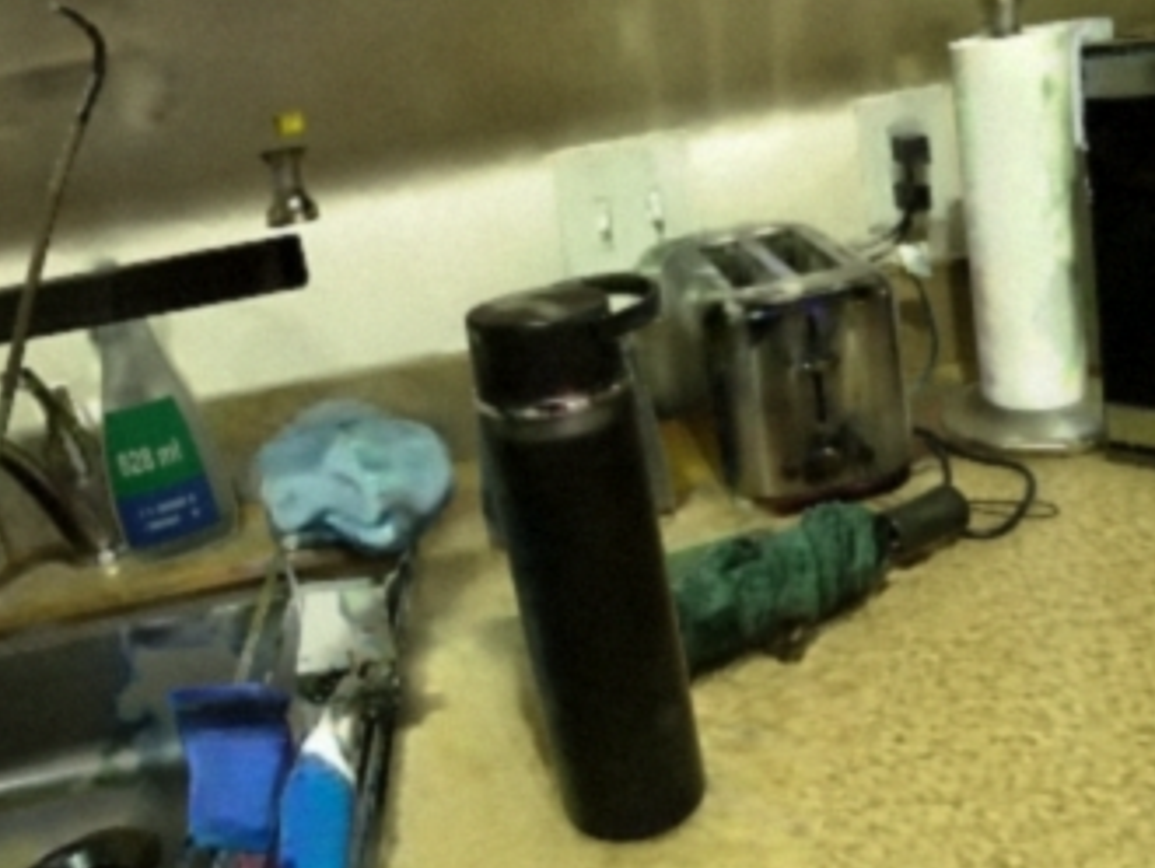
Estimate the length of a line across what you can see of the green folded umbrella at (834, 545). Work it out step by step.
Actual span ≈ 6.7 cm
Edge pixels: (817, 504), (862, 608)
Span in the image = √((862 - 817)² + (608 - 504)²) = 113 px
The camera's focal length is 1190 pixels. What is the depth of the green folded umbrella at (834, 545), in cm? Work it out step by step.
Distance = focal length × actual span / span in the image = 1190 × 6.7 / 113 = 70.6 cm
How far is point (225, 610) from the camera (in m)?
0.958
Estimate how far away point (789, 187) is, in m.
1.054
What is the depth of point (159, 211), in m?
1.005
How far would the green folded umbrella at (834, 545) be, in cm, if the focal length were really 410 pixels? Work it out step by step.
Distance = focal length × actual span / span in the image = 410 × 6.7 / 113 = 24.3 cm
